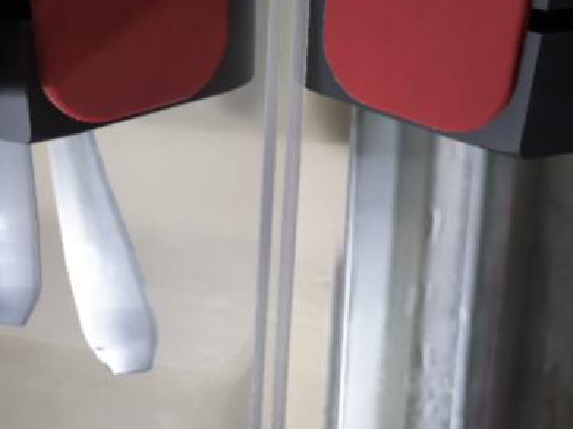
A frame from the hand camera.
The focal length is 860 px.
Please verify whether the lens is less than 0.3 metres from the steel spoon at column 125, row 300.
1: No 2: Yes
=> 2
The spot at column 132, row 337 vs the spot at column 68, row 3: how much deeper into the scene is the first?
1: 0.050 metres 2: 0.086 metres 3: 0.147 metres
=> 2
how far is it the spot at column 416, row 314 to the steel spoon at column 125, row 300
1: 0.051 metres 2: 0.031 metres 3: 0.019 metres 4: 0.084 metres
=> 4
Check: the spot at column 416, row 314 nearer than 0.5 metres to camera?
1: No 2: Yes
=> 2
